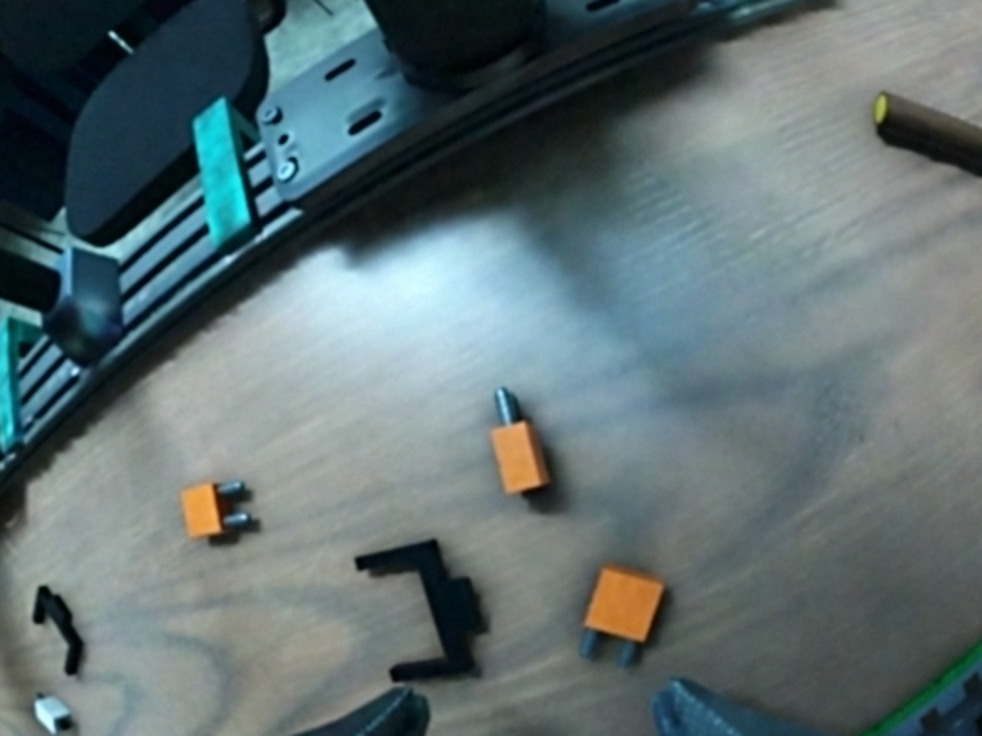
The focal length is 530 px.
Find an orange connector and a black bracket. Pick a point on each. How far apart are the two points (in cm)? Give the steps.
Orange connector: pixel (522, 471), depth ≈ 17.2 cm
Black bracket: pixel (455, 607), depth ≈ 17.9 cm
Offset across the image ≈ 6.1 cm
Depth offset = 17.9 − 17.2 = 0.7 cm
Distance = √(offset across the image² + depth offset²) = √(6.1² + 0.7²) = 6.1 cm
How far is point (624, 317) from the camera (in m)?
0.20
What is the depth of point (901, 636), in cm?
15.5
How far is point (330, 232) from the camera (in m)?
0.23
